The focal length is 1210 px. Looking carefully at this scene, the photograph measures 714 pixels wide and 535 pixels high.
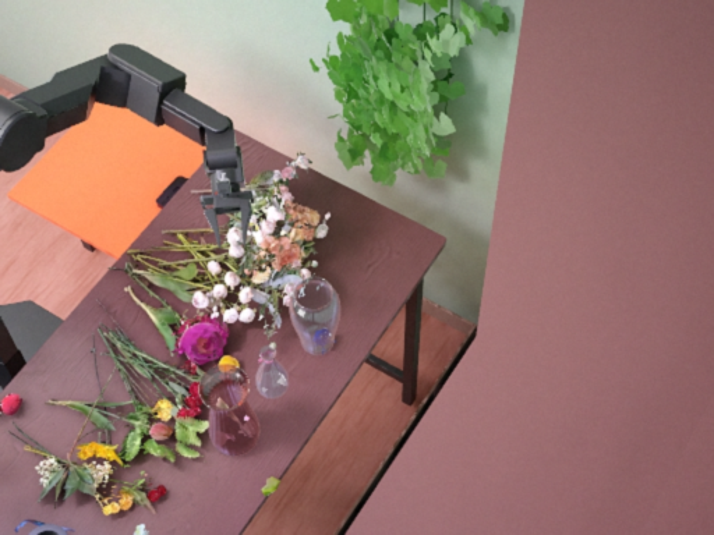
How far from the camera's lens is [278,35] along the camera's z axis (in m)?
2.893

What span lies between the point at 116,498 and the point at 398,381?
1072 millimetres

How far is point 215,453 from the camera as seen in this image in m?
2.451

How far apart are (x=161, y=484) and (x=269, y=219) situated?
62.4cm

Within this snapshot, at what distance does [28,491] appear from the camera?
241.3cm

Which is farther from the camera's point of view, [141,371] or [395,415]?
[395,415]

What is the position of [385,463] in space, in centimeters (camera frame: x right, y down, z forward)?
(7.6, 51.9, 319.2)

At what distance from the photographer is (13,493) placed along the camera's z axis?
241.0cm

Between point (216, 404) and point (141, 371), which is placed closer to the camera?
point (216, 404)

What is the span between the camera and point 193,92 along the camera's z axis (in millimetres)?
3328

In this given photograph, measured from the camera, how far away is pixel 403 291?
8.699ft

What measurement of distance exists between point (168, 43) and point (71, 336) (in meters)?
0.967

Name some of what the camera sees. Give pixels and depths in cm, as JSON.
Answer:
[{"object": "hanging green ivy garland", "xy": [370, 80], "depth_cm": 252.3}, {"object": "green fern leaves", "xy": [134, 438], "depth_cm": 245.0}, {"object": "red flower", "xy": [141, 495], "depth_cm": 239.2}, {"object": "green leaf branch", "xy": [88, 475], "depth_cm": 236.9}, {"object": "clear glass vase", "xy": [320, 296], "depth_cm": 251.9}, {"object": "grey leaf spray", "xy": [262, 300], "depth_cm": 255.5}]

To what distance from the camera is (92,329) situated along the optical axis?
2611mm

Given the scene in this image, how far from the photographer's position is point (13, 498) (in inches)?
94.70

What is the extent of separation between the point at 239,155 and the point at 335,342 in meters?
0.474

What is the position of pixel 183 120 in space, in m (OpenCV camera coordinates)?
(-0.348, -0.295, 2.414)

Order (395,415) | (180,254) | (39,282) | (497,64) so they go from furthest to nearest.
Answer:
(39,282) > (395,415) > (180,254) > (497,64)
